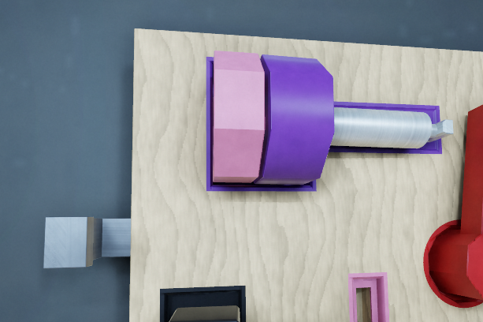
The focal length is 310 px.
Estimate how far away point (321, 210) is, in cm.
12.1
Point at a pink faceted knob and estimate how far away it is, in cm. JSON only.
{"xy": [247, 78], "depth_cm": 9.0}
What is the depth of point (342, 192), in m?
0.122
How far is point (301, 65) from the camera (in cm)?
10.0
